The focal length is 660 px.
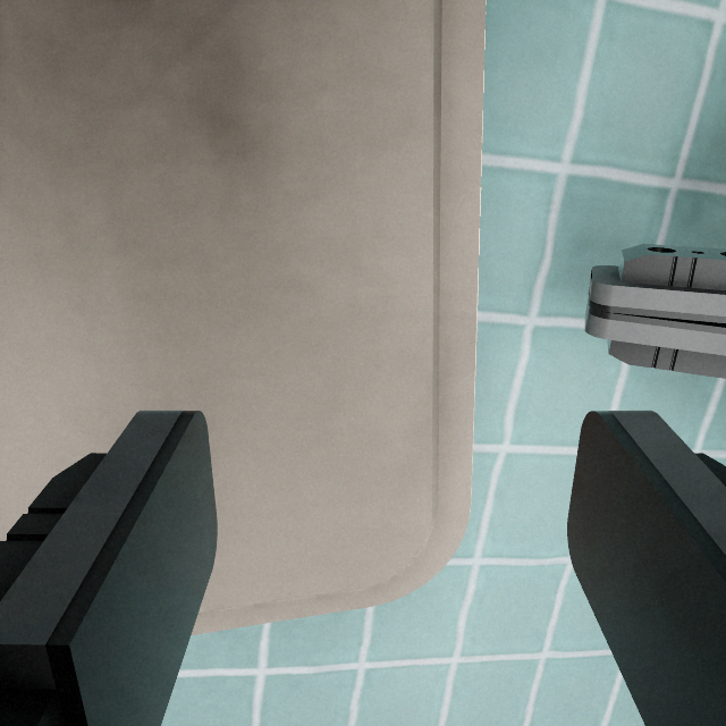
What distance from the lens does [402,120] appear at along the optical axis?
12.7cm

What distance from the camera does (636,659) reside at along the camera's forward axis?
0.210 ft

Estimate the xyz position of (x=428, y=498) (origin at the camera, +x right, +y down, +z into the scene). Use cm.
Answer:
(1.6, 3.3, 16.2)

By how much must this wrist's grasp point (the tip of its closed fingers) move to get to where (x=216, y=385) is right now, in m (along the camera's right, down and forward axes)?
(-0.035, -0.011, 0.064)

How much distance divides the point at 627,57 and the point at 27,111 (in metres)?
0.161

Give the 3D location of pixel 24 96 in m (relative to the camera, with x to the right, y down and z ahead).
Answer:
(-0.060, -0.047, 0.116)

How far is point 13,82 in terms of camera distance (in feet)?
0.376

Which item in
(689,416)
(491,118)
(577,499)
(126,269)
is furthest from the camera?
(689,416)

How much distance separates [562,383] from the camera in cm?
22.6

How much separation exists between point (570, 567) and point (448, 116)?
190 mm

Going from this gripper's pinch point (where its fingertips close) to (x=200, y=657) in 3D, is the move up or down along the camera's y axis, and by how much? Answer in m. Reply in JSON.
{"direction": "down", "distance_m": 0.091}

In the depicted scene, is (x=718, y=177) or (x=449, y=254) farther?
(x=718, y=177)

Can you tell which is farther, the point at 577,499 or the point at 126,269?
the point at 126,269

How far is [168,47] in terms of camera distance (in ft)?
0.383

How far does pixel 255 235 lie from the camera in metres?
0.131

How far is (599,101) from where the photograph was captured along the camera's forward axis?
19.3cm

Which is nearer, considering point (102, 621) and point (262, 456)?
point (102, 621)

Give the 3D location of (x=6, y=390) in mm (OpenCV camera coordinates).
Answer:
(-73, 6, 134)

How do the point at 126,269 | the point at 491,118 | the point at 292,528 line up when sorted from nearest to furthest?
1. the point at 126,269
2. the point at 292,528
3. the point at 491,118

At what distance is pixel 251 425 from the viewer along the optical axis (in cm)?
14.6

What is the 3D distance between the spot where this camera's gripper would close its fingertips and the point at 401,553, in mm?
95

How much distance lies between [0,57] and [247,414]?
3.17 inches

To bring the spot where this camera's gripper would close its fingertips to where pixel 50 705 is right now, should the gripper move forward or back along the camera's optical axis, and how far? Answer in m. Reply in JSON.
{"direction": "back", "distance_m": 0.033}

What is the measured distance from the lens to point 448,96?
5.13 inches

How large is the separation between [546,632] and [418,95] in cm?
22.4

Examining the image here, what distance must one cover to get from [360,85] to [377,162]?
14mm

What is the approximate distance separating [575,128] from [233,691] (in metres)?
0.230
